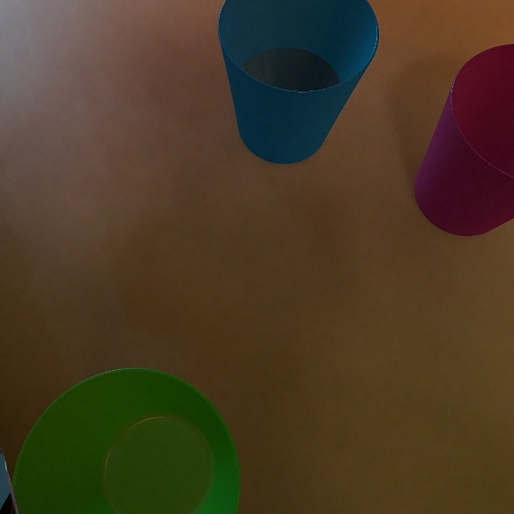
which direction should the robot hand go, and how much, to face the blue plastic cup at column 280, row 86 straight on
(a) right 1.6 cm; up 5.4 cm
(b) right 1.6 cm; down 5.4 cm
-> (a)
Looking down the gripper's axis, how far ahead of the tips is the blue plastic cup at column 280, row 86?
(a) 21.5 cm
(b) 41.8 cm
(c) 158.3 cm
(d) 81.3 cm
-> (a)
